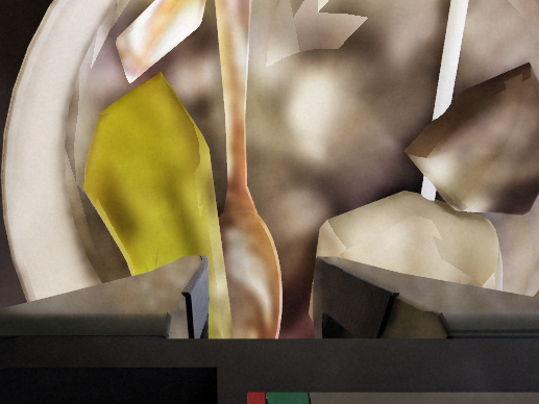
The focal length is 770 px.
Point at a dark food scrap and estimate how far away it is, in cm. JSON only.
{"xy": [505, 162], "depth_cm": 26.3}
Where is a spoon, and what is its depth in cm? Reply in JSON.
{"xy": [250, 276], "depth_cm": 28.0}
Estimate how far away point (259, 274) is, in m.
0.278
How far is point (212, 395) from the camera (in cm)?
7.4
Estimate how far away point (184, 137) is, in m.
0.264
